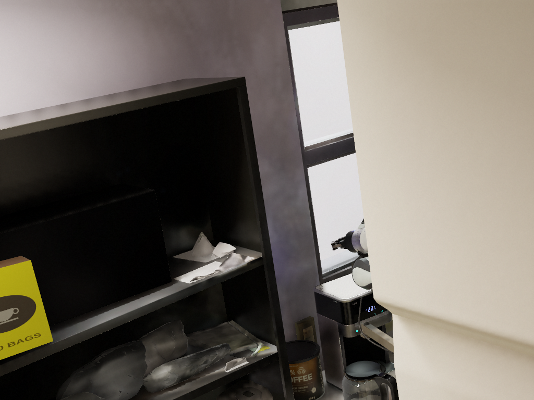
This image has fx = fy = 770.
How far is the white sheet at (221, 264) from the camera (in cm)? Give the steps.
True span ≈ 20.8 cm
Edge pixels: (181, 281), (244, 255)
Span in the image = √((244 − 181)² + (281 − 255)²) = 68 px
Distance = focal length × true span ÷ span in the image = 770 × 20.8 ÷ 68 = 235.5 cm
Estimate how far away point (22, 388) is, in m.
2.206
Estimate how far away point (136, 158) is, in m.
2.348
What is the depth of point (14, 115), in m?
2.063
